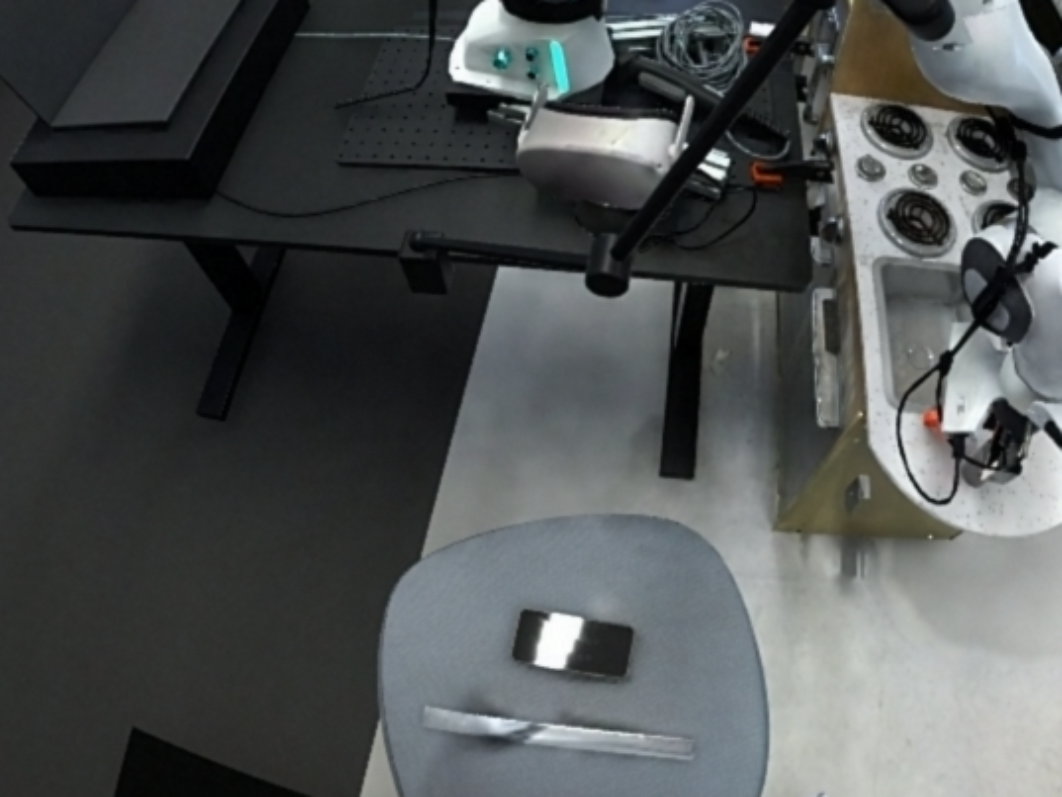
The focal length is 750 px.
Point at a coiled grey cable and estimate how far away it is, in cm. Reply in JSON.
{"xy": [708, 14], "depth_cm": 102.7}
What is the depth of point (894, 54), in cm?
111.5
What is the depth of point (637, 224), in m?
0.579
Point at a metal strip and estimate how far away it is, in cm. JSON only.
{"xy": [432, 718], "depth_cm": 83.6}
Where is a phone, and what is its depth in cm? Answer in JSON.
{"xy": [534, 631], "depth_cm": 88.2}
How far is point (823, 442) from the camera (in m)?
1.109
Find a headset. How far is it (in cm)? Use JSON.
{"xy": [552, 143], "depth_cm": 80.0}
